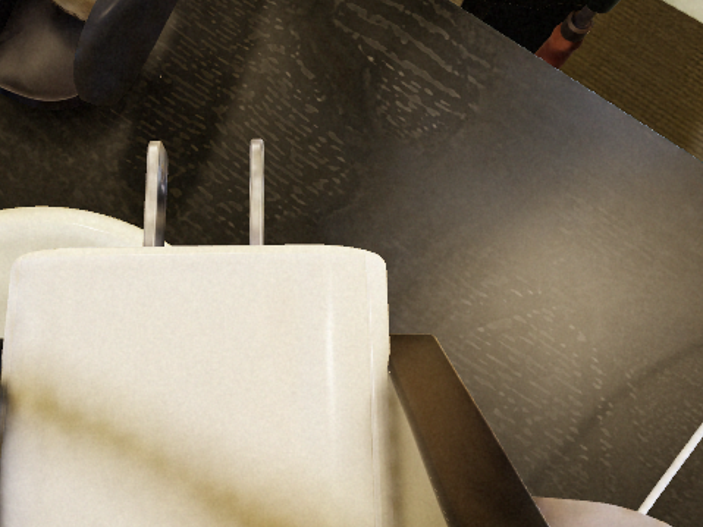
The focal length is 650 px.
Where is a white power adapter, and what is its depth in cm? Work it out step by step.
Pixel: (269, 395)
Edge pixels: (1, 355), (388, 355)
Apparent size = 388 − 1 = 387 px
Physical size ≈ 3.9 cm
Distance from the camera = focal length × physical size ÷ apparent size = 650 × 3.9 ÷ 387 = 6.6 cm
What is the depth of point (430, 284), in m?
0.346
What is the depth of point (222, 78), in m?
0.372
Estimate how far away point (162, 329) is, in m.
0.063
